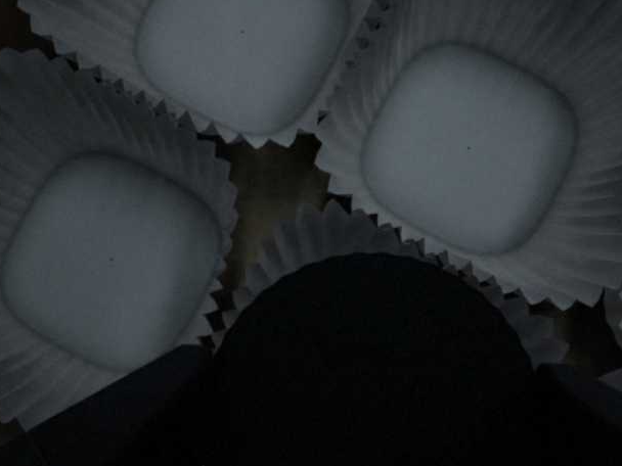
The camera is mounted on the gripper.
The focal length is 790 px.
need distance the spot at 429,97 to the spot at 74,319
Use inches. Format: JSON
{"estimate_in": 3.4}

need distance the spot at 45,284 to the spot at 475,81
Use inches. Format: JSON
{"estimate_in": 3.9}

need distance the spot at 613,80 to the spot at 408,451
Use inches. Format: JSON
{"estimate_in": 3.5}

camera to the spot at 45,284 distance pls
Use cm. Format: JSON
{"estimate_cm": 16.2}

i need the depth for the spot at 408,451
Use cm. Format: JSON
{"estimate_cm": 10.3}

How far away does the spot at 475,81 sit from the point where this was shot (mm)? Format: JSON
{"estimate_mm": 167}

